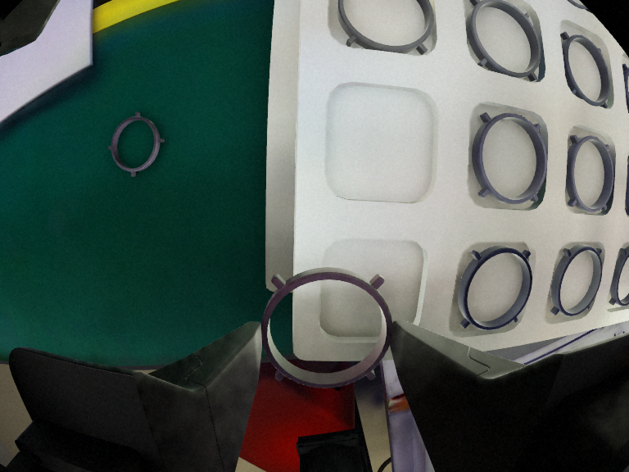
### Would you say the spot at pixel (242, 339) lies more than 20cm from where the camera is?
no

### In this picture, how far from the camera is the spot at pixel (565, 27)? Roughly is fine.
13cm

### Is the spot at pixel (453, 239) out past 7.1cm from the camera?
yes

### Work out how far the spot at pixel (385, 7) is from the camera's viewpoint. Roughly is fine.
13cm

### Along the viewing direction, how far away is the spot at pixel (336, 212)? Roughly is fine.
14cm

### The spot at pixel (296, 408) or the spot at pixel (590, 85): which one is farther away from the camera?
the spot at pixel (296, 408)

